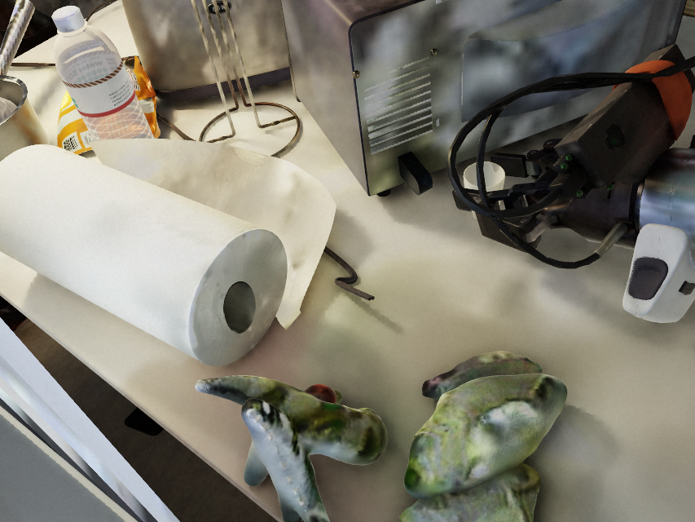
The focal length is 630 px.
Relative to the camera, is the paper towel roll located at (151, 218) nearer than pixel (613, 37)? -> Yes.
Find the real distance, not the image one, between the power cord located at (340, 282) and the paper towel roll located at (151, 218). Use millimetres. -> 177mm.
What's the distance to the power cord located at (340, 282) from the camera position, in millimetres? -> 577mm.
If you stretched a string from the green cloth located at (476, 470) straight to pixel (592, 270), how long would it be, in millimetres? -> 236mm.
I want to know how far pixel (662, 170) is from the water bottle located at (108, 97). Use millimetres. -> 519mm.
What distance separates the water bottle located at (108, 97) from the camera, in millimetres? -> 644mm.
How far away does pixel (662, 170) sit from the point where this was shot, in millimetres? -> 443mm.
